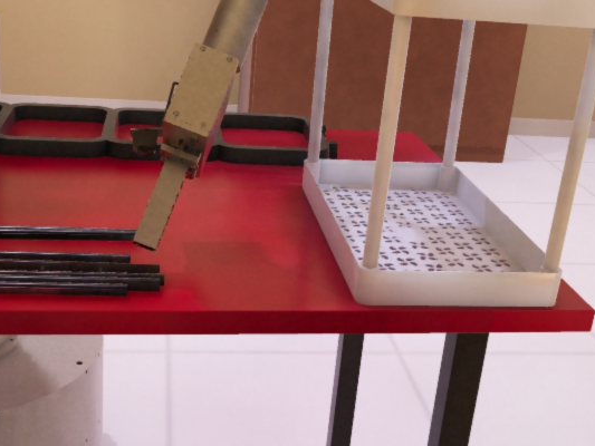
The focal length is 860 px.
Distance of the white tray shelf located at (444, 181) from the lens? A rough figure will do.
roughly 1.16 metres
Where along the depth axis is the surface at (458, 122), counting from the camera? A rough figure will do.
roughly 1.13 metres
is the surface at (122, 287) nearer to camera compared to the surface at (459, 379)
yes
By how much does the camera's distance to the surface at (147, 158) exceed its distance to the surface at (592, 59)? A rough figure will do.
roughly 0.41 metres
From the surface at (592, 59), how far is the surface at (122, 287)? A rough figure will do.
roughly 0.47 metres
